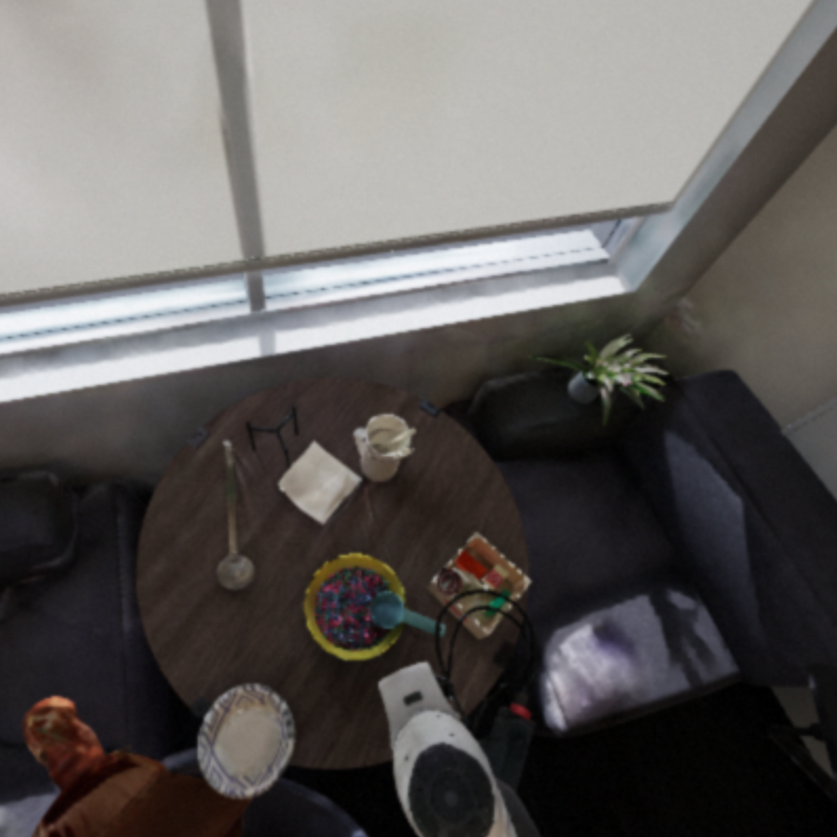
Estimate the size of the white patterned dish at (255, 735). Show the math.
Real span ≈ 14.9 cm
Opposite edges: (197, 741), (293, 741)
Apparent span = 293 − 197 = 96 px
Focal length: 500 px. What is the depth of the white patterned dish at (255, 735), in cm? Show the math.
Distance = focal length × real span / apparent span = 500 × 14.9 / 96 = 77.6 cm
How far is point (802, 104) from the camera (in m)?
1.17
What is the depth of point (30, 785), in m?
1.27
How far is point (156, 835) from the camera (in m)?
0.97
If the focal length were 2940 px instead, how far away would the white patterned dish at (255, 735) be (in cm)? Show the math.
Distance = focal length × real span / apparent span = 2940 × 14.9 / 96 = 456.3 cm
